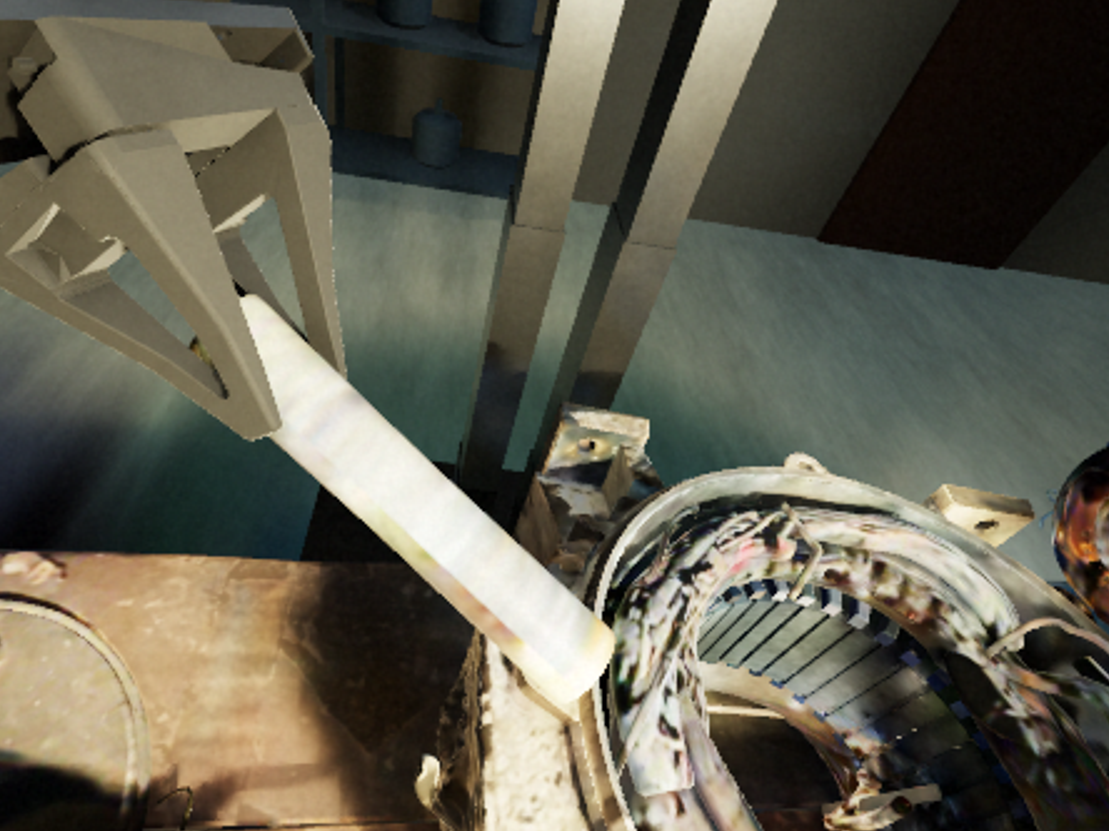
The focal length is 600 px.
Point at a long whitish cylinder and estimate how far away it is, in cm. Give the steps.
Pixel: (490, 592)
Opposite edges: (377, 532), (437, 469)
Size in pixels = √((437 - 377)² + (532 - 469)²) = 87 px
True size ≈ 2.5 cm
Distance from the camera = focal length · true size / size in pixels = 600 · 2.5 / 87 = 17.2 cm
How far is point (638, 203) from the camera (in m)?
0.476
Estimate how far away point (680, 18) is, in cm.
43.1
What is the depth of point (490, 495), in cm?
73.4
